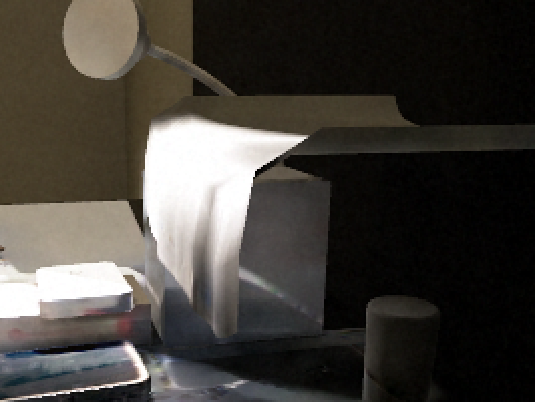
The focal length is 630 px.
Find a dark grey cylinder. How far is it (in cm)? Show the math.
Location: (391, 398)
Opposite edges: (364, 359), (434, 362)
Size in the image = √((434 - 364)² + (362 - 359)²) = 70 px
Real size ≈ 3.9 cm
Depth = focal length × real size / size in the image = 630 × 3.9 / 70 = 35.1 cm
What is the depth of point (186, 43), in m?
1.226
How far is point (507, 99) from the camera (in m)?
0.361
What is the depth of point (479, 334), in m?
0.398
